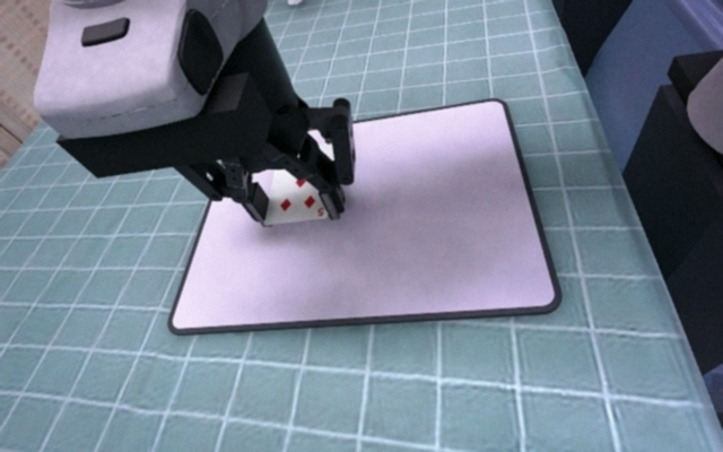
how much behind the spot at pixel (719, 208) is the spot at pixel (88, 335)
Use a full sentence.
The additional distance from the camera to the spot at pixel (88, 335), beyond the spot at pixel (719, 208), is 5.3 cm.
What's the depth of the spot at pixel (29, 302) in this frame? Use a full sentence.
The distance from the camera to the spot at pixel (29, 302) is 38.0 cm.
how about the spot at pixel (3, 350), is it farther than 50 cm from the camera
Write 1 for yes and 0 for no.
0
